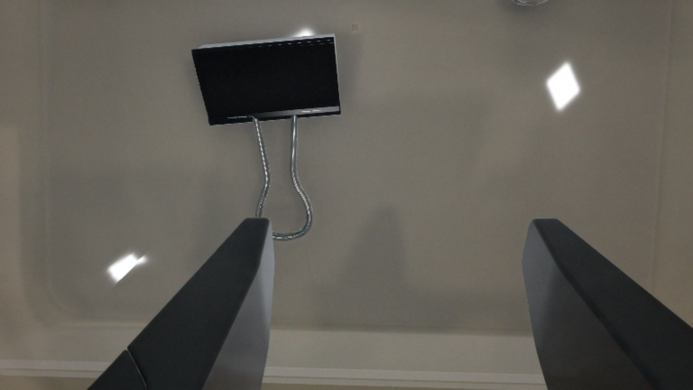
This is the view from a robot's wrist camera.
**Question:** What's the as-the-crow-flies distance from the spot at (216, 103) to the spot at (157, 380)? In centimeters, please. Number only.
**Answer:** 9.4

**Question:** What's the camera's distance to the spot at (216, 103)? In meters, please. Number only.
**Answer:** 0.153

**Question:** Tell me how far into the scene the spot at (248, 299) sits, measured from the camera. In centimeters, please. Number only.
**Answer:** 8.6

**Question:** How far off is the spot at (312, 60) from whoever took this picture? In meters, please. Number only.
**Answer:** 0.146

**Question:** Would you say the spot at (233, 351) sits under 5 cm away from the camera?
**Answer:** No.

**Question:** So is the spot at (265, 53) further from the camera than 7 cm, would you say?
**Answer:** Yes.

